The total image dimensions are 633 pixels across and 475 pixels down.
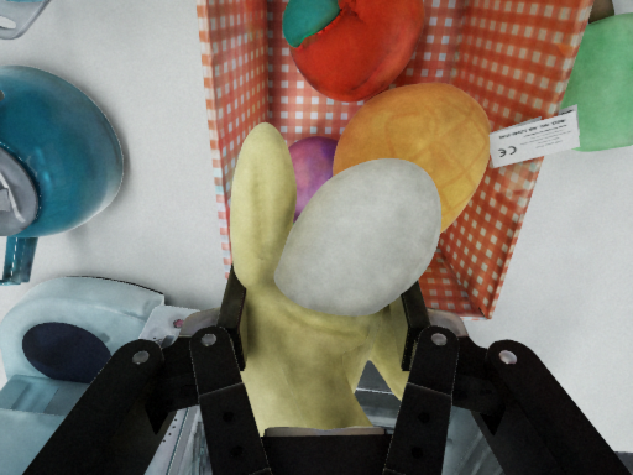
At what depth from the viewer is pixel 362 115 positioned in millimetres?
239

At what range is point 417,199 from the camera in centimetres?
13.0

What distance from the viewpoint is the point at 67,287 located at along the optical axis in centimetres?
37.6

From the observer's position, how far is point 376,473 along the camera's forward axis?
0.096 meters

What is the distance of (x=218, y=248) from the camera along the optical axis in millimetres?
381

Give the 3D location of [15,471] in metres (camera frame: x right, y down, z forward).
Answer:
(-0.171, 0.133, 0.243)

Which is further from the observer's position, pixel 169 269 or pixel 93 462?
pixel 169 269

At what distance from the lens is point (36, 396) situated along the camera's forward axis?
0.390 m

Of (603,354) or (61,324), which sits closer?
(61,324)

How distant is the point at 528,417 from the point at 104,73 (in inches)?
12.94

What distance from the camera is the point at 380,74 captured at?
0.758 ft

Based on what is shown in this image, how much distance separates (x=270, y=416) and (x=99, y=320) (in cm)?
28.0

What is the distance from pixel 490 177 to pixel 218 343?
209 mm

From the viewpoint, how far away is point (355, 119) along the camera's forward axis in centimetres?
24.4

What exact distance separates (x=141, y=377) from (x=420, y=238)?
0.089 metres

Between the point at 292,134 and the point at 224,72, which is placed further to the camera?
the point at 292,134

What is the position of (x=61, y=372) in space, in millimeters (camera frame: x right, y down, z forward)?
(-241, 128, 405)
